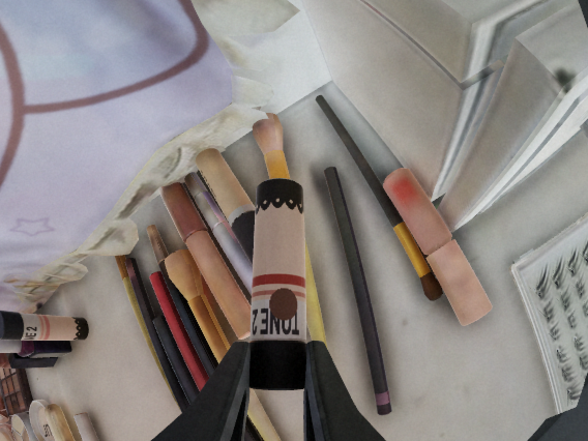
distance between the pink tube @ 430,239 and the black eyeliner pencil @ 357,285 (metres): 0.040
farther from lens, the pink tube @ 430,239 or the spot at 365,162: spot at 365,162
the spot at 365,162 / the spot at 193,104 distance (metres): 0.094
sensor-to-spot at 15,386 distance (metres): 0.209
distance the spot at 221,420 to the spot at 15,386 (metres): 0.333
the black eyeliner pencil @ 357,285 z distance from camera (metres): 0.151
